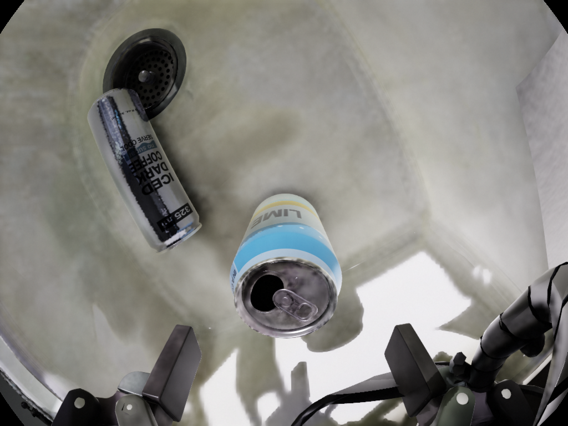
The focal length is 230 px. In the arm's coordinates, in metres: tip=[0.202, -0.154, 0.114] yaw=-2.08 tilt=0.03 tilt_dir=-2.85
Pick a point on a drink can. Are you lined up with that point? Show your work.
Drink can: pixel (298, 292)
Going straight down, the gripper lands at: (291, 300)
Gap right in the image ~ 0.004 m
Gap up in the image ~ 0.006 m
Image right, in the arm's axes = (cos(yaw), sin(yaw)) = (cos(-2.08), sin(-2.08)) = (-0.487, -0.873)
Image up, in the arm's axes = (-sin(yaw), cos(yaw)) = (0.873, -0.487)
Move = gap right * image right + gap up * image up = 0.004 * (-0.487, -0.873) + 0.006 * (0.873, -0.487) = (0.003, -0.006) m
Goal = tip + move = (0.202, -0.154) + (0.003, -0.006) = (0.205, -0.160) m
Length of the move = sqrt(0.003**2 + (-0.006)**2) = 0.007 m
Lined up (within 0.02 m)? 0.007 < 0.02, so yes
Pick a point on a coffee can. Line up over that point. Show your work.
Coffee can: pixel (156, 182)
Going straight down, the gripper lands at: (291, 300)
Gap right in the image ~ -0.107 m
Gap up in the image ~ 0.050 m
Image right, in the arm's axes = (cos(yaw), sin(yaw)) = (cos(-2.08), sin(-2.08)) = (-0.487, -0.873)
Image up, in the arm's axes = (-sin(yaw), cos(yaw)) = (0.873, -0.487)
Move = gap right * image right + gap up * image up = -0.107 * (-0.487, -0.873) + 0.050 * (0.873, -0.487) = (0.096, 0.069) m
Goal = tip + move = (0.202, -0.154) + (0.096, 0.069) = (0.298, -0.085) m
Length of the move = sqrt(0.096**2 + 0.069**2) = 0.118 m
Lined up before the move (within 0.02 m)? 0.118 >= 0.02, so no
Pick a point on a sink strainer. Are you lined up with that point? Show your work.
Sink strainer: pixel (153, 63)
Going straight down, the gripper lands at: (291, 300)
Gap right in the image ~ -0.148 m
Gap up in the image ~ 0.179 m
Image right, in the arm's axes = (cos(yaw), sin(yaw)) = (cos(-2.08), sin(-2.08)) = (-0.487, -0.873)
Image up, in the arm's axes = (-sin(yaw), cos(yaw)) = (0.873, -0.487)
Move = gap right * image right + gap up * image up = -0.148 * (-0.487, -0.873) + 0.179 * (0.873, -0.487) = (0.228, 0.042) m
Goal = tip + move = (0.202, -0.154) + (0.228, 0.042) = (0.430, -0.112) m
Length of the move = sqrt(0.228**2 + 0.042**2) = 0.232 m
Lined up (within 0.02 m)? 0.232 >= 0.02, so no
